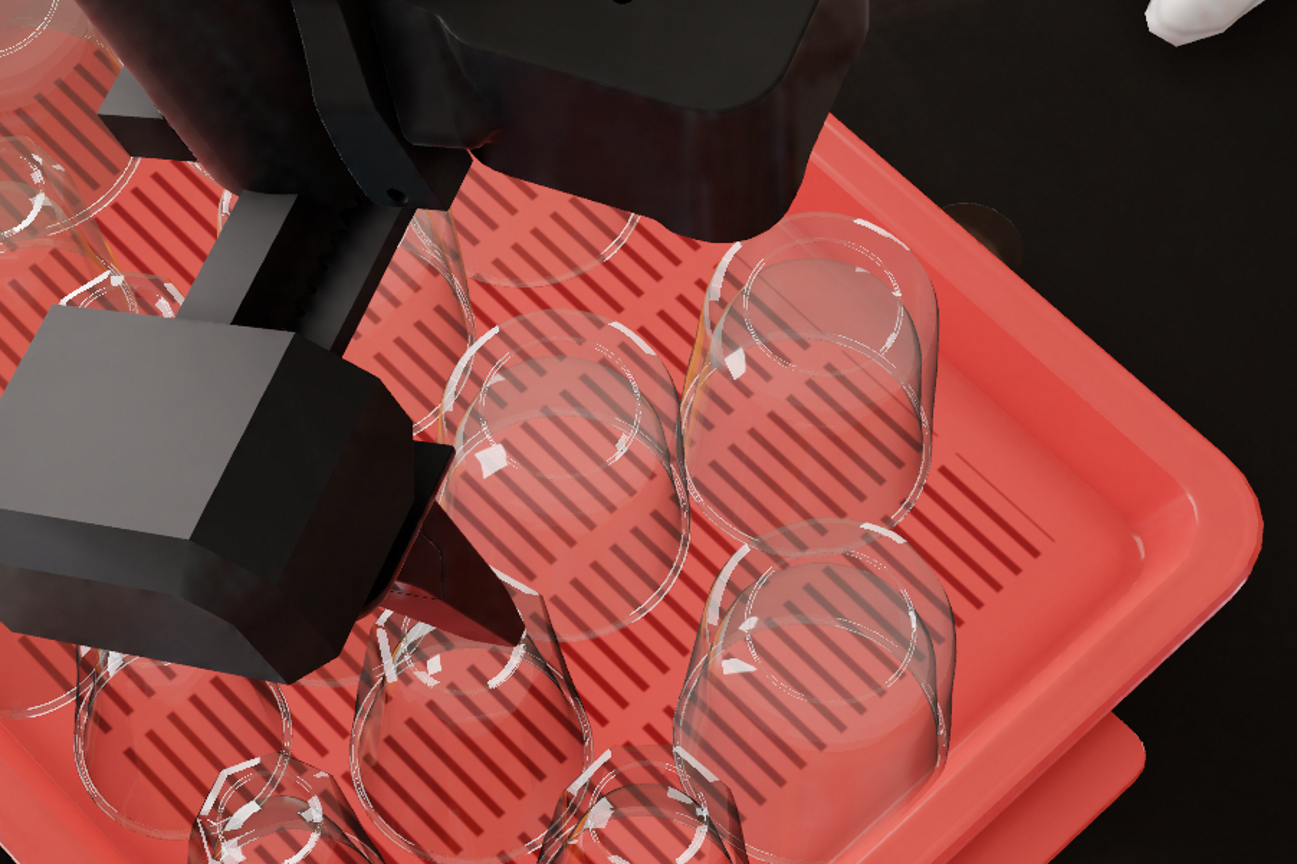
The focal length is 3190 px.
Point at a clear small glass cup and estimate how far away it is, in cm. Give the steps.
Pixel: (821, 607)
Opposite edges: (690, 657), (950, 730)
Span in the image = √((950 - 690)² + (730 - 657)²) = 270 px
Actual span ≈ 5.3 cm
Depth = focal length · actual span / span in the image = 3190 · 5.3 / 270 = 62.6 cm
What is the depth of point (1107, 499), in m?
0.68
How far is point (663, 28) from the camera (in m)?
0.41
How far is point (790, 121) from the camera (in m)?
0.41
